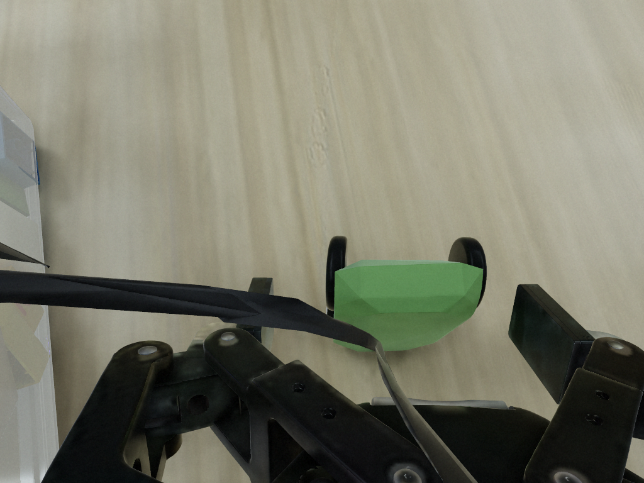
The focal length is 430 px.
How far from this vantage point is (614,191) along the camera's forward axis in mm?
269

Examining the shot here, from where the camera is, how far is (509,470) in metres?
0.08

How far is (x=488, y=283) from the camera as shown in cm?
24.8

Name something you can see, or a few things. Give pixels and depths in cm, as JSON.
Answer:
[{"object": "green toy car", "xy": [431, 311], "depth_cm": 14.7}]

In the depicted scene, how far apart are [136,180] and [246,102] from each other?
8.7 centimetres

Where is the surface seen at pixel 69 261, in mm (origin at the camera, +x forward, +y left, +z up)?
(250, 147, -12)

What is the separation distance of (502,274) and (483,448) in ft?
0.61

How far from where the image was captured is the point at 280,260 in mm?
252

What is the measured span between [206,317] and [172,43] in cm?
19.8

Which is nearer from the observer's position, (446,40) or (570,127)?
(570,127)

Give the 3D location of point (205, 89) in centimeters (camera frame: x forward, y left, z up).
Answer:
(29.2, 7.9, 10.3)

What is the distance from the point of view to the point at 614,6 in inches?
12.64

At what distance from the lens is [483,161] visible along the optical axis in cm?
27.5

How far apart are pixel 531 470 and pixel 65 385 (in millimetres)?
234

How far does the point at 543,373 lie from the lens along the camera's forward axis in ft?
0.43

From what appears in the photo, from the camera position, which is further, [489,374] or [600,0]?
[600,0]

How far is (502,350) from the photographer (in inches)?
9.28

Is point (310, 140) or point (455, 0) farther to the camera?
point (455, 0)
